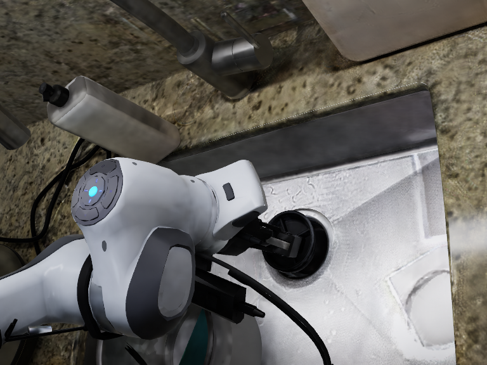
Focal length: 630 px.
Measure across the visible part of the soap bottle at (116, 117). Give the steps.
Real span ≈ 7.2 cm
Edges: (101, 146), (127, 99)
Span in the image = √((127 − 101)² + (146 − 99)²) = 54 px
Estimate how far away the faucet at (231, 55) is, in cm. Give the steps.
Real span ≈ 8.9 cm
Edges: (195, 31), (252, 70)
Span in the image = √((252 − 195)² + (70 − 31)²) = 69 px
Distance from the camera = focal length × real span ÷ span in the image = 630 × 8.9 ÷ 69 = 81.3 cm
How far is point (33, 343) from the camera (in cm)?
89.7
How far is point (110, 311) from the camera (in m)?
0.607
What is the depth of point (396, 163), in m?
0.844
